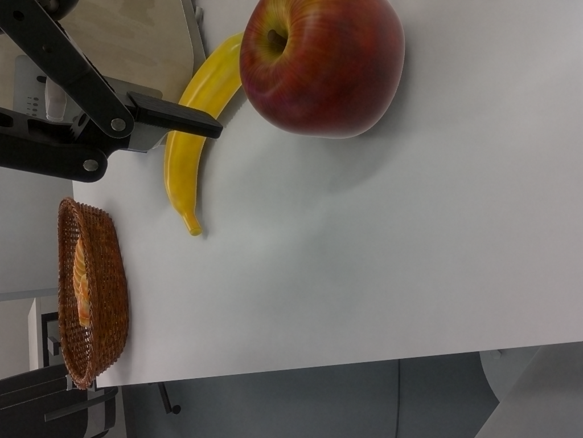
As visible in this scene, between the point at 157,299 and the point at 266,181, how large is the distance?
282 millimetres

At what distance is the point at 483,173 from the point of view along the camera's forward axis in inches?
5.74

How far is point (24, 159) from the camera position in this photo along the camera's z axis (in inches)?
4.28

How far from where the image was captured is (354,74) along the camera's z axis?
0.135 m

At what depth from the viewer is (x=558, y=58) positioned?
126 millimetres

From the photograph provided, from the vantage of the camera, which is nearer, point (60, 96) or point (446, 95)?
point (446, 95)

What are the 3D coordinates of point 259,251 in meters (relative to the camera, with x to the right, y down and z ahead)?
(-0.027, 0.028, 0.269)

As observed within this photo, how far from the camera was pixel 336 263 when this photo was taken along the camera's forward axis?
0.685 feet

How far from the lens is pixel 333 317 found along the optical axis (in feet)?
0.692

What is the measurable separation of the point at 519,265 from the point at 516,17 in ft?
0.346

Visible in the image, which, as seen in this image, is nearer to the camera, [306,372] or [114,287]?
[114,287]

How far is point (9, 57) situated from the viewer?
23.0 cm

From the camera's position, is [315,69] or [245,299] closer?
[315,69]

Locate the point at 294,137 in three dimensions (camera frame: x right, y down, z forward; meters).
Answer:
(0.002, -0.061, 0.238)

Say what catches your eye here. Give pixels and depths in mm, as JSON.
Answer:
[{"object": "brown wicker basket", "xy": [103, 347], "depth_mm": 488}, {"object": "red apple", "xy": [325, 42], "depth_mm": 129}]

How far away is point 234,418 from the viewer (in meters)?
1.694

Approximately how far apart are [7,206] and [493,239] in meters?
1.691

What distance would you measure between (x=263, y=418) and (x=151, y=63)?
1.635 meters
